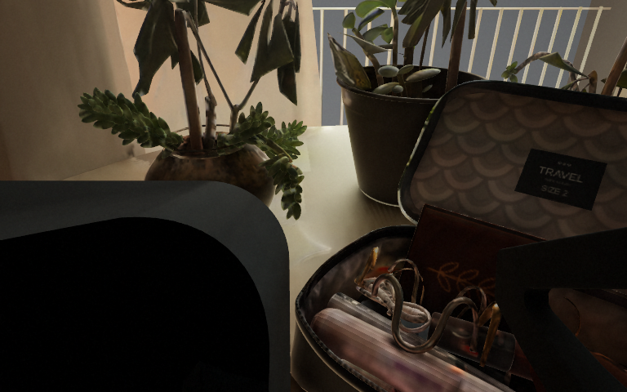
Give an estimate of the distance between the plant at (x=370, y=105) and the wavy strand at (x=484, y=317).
approx. 0.196 meters
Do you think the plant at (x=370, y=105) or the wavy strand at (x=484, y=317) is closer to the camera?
the wavy strand
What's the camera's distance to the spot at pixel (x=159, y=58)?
approx. 0.270 meters
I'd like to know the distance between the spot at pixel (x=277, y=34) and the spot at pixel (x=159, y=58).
approx. 0.085 meters
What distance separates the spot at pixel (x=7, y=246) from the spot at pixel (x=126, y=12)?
approx. 0.562 meters
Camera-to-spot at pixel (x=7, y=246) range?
approx. 0.030 meters
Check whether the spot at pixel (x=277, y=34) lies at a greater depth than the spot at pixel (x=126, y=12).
no
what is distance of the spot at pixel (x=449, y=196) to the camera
approx. 0.279 meters
